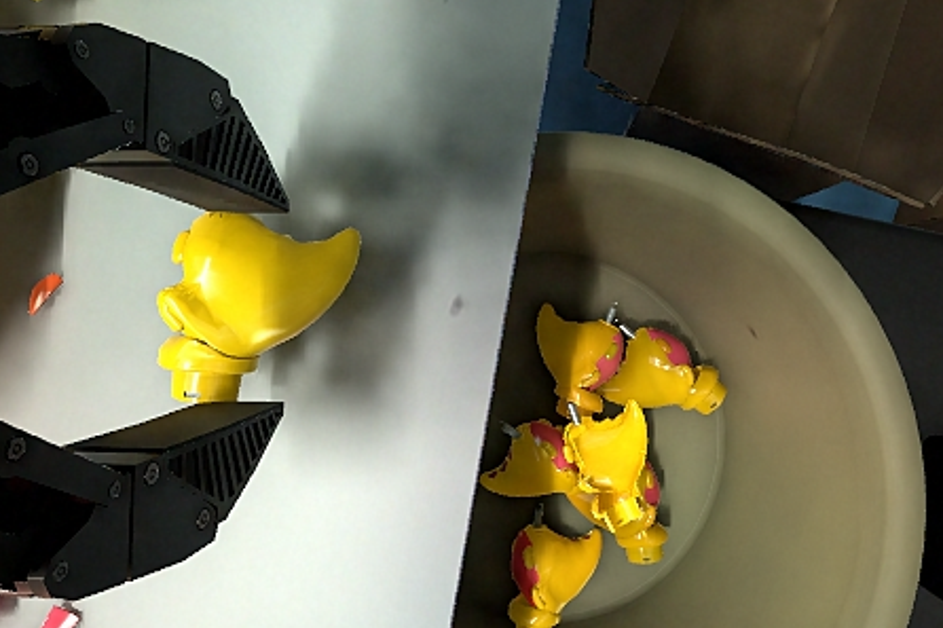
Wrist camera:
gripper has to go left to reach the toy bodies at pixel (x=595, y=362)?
no
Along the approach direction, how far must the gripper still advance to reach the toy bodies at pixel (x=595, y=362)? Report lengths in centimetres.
17.4 cm
